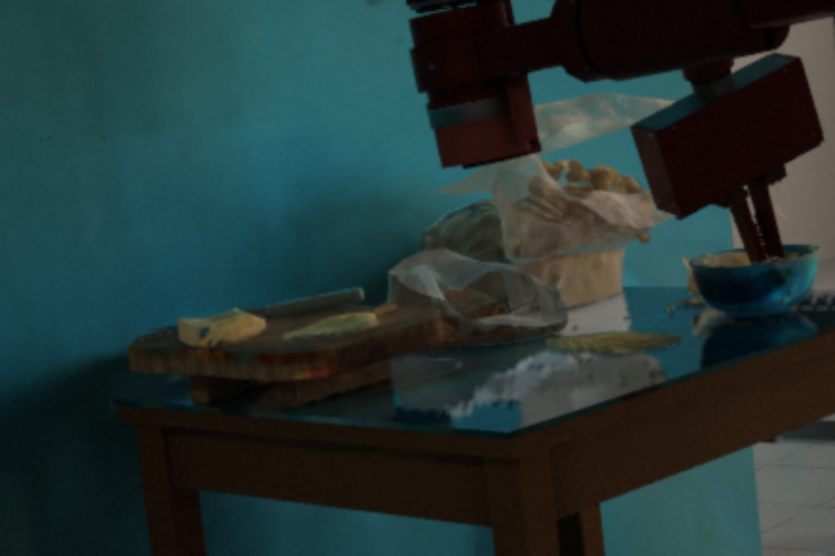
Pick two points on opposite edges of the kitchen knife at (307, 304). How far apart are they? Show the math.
Real size ≈ 9.3 cm
Edges: (263, 313), (362, 293)
Apparent size = √((362 − 263)² + (313 − 293)²) = 101 px
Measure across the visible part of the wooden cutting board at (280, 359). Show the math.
Real size ≈ 24.5 cm
Edges: (144, 373), (436, 344)
Apparent size = √((436 − 144)² + (373 − 344)²) = 293 px
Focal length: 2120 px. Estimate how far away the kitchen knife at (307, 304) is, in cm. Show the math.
Distance = focal length × real size / apparent size = 2120 × 9.3 / 101 = 195.2 cm
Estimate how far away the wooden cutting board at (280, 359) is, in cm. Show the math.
Distance = focal length × real size / apparent size = 2120 × 24.5 / 293 = 177.3 cm
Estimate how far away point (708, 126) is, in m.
1.852
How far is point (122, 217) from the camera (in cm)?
190.9
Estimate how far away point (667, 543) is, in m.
2.540
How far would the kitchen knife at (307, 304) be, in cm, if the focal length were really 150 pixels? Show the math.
Distance = focal length × real size / apparent size = 150 × 9.3 / 101 = 13.8 cm
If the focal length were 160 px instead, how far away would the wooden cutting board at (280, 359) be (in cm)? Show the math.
Distance = focal length × real size / apparent size = 160 × 24.5 / 293 = 13.4 cm
